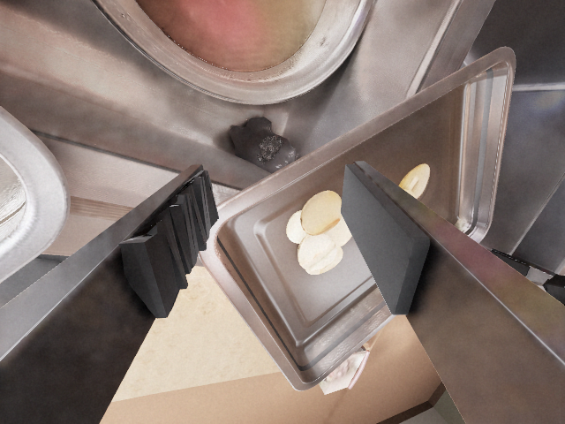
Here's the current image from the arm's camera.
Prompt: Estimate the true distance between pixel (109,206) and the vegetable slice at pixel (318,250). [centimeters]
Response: 17.3

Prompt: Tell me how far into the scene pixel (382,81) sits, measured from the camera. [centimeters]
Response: 28.2

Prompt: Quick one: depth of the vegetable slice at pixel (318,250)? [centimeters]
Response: 23.4

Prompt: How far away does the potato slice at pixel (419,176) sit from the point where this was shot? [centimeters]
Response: 27.7

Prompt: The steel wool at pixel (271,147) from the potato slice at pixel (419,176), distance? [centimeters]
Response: 21.5

